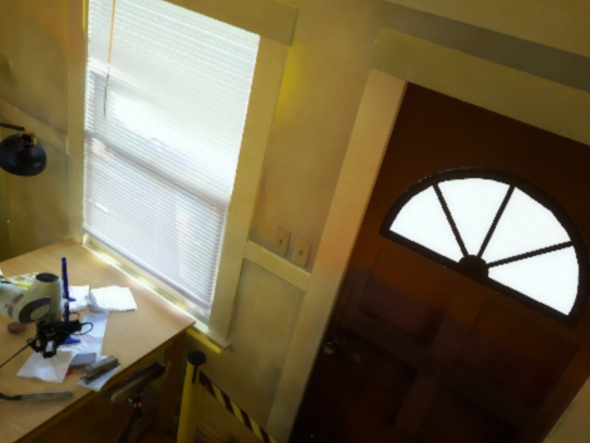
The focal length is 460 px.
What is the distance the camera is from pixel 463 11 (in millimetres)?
1252

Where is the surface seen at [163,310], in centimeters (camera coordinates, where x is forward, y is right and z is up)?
(224.0, -61.6, -42.4)

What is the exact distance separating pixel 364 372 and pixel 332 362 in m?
0.148

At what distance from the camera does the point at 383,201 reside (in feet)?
5.154

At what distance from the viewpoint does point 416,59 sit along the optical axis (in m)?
1.342

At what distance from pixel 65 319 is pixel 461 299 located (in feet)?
4.978

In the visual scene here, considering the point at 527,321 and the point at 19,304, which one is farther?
the point at 19,304

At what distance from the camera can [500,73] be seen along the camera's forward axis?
4.031 feet

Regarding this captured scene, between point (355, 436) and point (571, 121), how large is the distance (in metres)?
1.511

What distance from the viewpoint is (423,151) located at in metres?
1.443

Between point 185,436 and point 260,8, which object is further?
point 185,436

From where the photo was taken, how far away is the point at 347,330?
5.978 ft

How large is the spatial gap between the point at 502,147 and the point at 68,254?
7.038ft

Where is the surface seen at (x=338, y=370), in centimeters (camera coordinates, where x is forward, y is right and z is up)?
(191.8, 18.6, -62.7)

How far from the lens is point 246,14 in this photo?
1.611m

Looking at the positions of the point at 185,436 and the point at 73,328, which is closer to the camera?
the point at 73,328

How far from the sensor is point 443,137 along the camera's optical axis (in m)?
1.396

